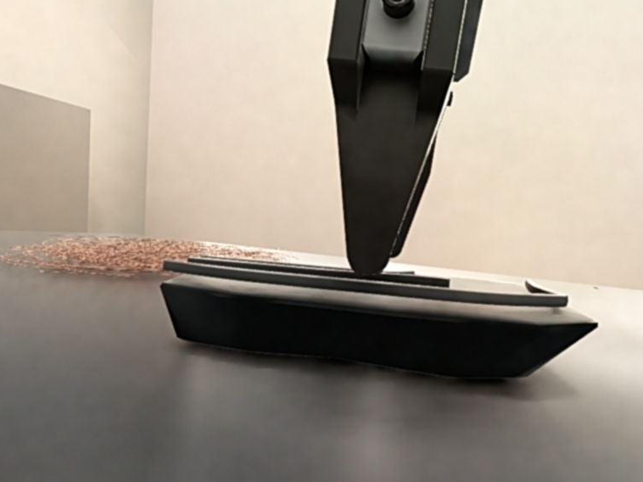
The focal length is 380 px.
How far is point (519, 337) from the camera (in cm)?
8.7
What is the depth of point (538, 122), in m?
1.24
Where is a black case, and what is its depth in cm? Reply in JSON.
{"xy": [517, 316], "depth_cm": 8.9}
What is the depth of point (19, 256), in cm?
27.5
